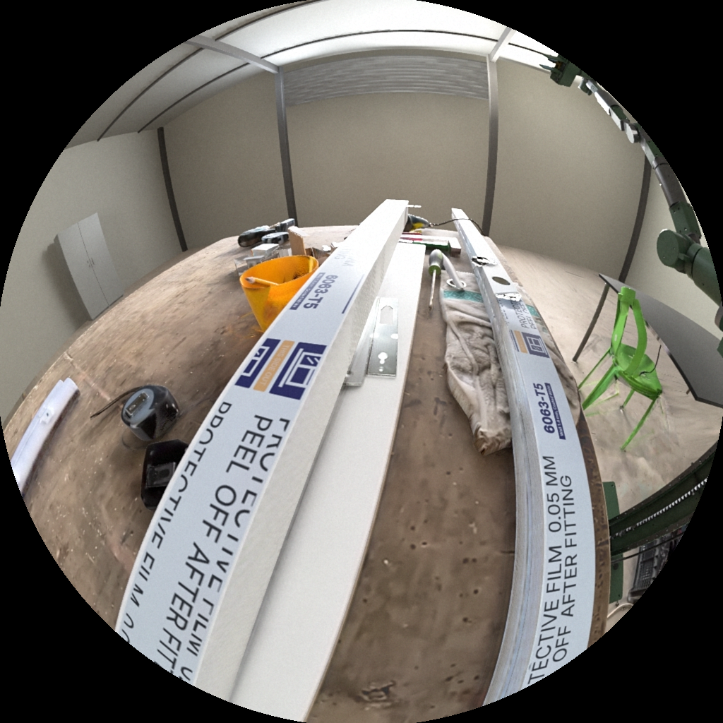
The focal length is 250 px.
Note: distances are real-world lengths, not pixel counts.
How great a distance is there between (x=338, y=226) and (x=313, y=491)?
3.182ft

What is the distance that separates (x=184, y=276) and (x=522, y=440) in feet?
3.02

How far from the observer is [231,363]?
12.38 inches

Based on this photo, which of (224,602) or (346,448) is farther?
(346,448)

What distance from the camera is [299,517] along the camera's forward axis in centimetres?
12.8

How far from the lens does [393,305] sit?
29.9 cm

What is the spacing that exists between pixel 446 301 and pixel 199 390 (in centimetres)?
39.4

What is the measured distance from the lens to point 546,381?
195 mm

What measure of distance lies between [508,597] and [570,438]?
0.14 meters

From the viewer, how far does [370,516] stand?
129mm

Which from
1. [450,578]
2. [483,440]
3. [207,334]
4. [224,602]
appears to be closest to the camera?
[224,602]

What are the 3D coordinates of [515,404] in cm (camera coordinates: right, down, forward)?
(15.0, 4.2, 21.1)

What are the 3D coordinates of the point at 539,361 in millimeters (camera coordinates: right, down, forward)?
(184, 0, 215)

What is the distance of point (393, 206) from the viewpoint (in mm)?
443

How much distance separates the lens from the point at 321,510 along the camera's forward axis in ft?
0.43

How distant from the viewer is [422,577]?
13.2 cm

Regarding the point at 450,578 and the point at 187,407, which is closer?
the point at 450,578
